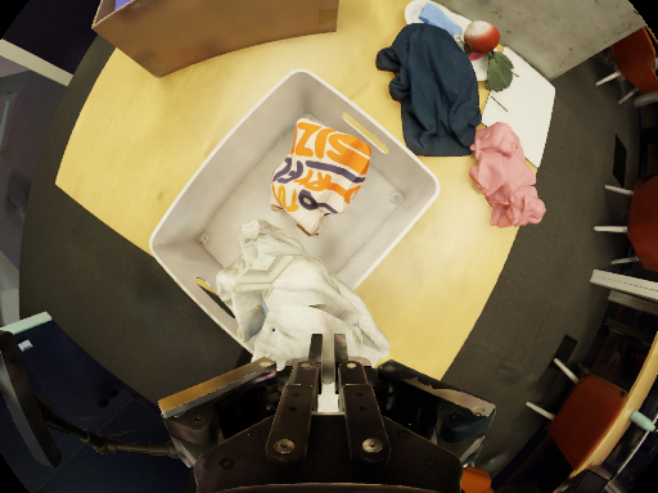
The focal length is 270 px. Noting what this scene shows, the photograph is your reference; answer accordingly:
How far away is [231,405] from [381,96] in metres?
0.580

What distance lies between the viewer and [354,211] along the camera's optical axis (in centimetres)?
51.2

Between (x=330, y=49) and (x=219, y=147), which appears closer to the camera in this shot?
(x=219, y=147)

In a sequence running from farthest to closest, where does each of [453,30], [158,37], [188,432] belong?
[453,30] > [158,37] > [188,432]

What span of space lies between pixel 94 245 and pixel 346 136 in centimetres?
179.5

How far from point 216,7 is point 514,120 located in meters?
0.703

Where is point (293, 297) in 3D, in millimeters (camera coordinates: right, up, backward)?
(-26, -38, -194)

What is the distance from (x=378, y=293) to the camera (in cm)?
53.5

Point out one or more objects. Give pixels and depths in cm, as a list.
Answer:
- dark blue cloth (427,60): 43.7 cm
- pink cloth (515,180): 48.2 cm
- small white whiteboard (533,98): 48.8 cm

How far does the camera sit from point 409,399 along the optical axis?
0.108m

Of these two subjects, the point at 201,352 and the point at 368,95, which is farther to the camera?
the point at 201,352

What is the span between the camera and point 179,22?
1.088ft

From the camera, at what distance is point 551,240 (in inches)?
49.60

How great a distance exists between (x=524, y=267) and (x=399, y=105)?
4.369ft

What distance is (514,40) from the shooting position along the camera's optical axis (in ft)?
1.431

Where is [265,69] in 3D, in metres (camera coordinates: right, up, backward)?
(-0.142, 0.394, -0.495)

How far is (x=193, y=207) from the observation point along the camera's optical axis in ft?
1.374

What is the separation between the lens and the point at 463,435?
0.227 feet
